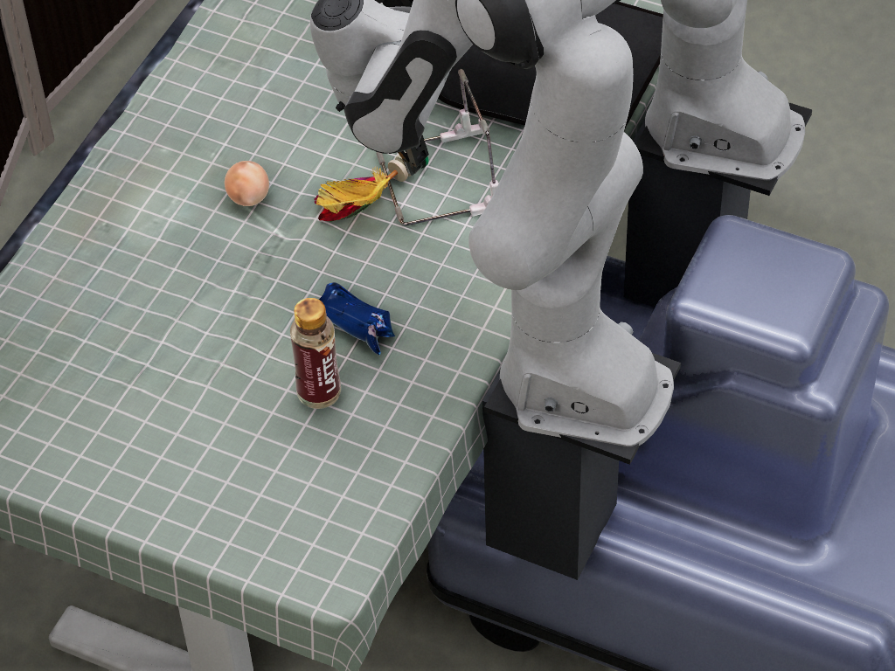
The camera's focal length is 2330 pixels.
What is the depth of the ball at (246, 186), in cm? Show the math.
Real size ~ 6.2 cm
Endpoints: (246, 160), (246, 205)
Apparent size = 205 - 160 = 45 px
Distance = focal length * real size / apparent size = 2330 * 6.2 / 45 = 321.0 cm
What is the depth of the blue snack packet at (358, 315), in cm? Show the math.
Real size ~ 11.0 cm
Endpoints: (324, 291), (388, 337)
Apparent size = sqrt((388 - 324)**2 + (337 - 291)**2) = 79 px
Distance = focal length * real size / apparent size = 2330 * 11.0 / 79 = 324.4 cm
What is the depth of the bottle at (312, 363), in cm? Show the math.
Real size ~ 5.3 cm
Endpoints: (294, 365), (336, 361)
Apparent size = sqrt((336 - 294)**2 + (365 - 361)**2) = 42 px
Distance = focal length * real size / apparent size = 2330 * 5.3 / 42 = 294.0 cm
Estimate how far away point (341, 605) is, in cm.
281.7
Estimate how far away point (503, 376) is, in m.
3.01
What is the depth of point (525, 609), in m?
3.42
